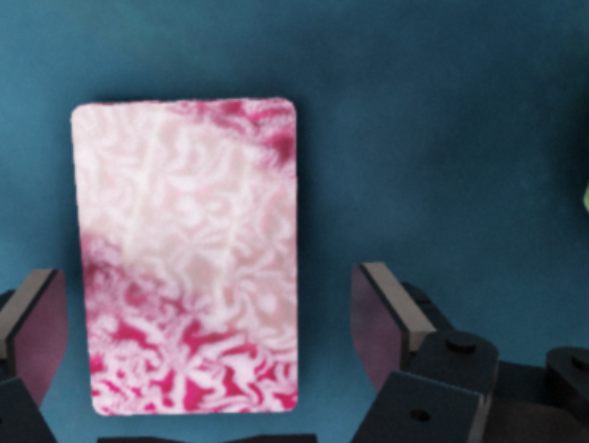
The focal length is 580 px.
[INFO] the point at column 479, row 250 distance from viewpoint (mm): 179
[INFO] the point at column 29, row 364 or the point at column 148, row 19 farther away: point at column 148, row 19
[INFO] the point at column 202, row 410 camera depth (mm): 169
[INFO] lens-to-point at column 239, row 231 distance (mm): 154
